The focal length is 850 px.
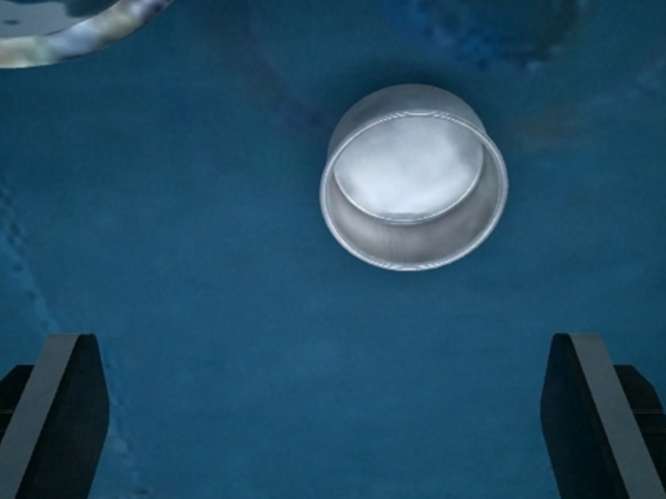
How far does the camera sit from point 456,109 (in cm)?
22.5

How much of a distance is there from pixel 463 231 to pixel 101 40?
0.120 metres

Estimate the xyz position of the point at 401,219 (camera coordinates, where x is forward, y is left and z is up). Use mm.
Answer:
(259, -21, 9)

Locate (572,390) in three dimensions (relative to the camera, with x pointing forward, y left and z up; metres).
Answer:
(0.132, -0.037, -0.022)

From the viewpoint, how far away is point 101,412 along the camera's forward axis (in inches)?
5.80

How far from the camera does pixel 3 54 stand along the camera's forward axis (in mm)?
169

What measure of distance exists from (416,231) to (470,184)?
2.1 cm

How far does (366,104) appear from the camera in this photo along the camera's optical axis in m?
0.230

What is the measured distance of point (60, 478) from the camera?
0.411ft

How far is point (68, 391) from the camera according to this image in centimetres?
12.9

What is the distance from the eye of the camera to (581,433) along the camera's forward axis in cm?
12.8

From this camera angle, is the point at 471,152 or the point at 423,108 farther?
the point at 471,152

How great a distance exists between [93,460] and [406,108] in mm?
121

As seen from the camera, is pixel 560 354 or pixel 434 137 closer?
pixel 560 354

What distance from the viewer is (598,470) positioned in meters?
0.119

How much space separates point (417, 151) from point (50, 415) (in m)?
0.148
